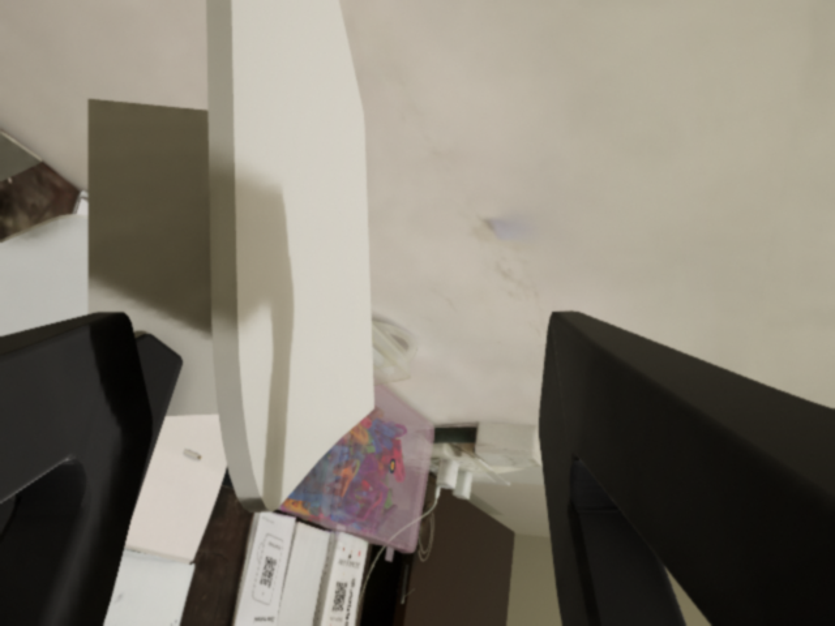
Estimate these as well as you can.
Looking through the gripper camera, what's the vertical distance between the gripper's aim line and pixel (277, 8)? up: 1.2 in
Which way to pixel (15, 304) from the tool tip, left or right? left
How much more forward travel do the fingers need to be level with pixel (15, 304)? 11.0 in
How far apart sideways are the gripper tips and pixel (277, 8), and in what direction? left: 0.3 in
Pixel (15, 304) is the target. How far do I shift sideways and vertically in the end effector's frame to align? left: 7.9 in; down: 5.9 in
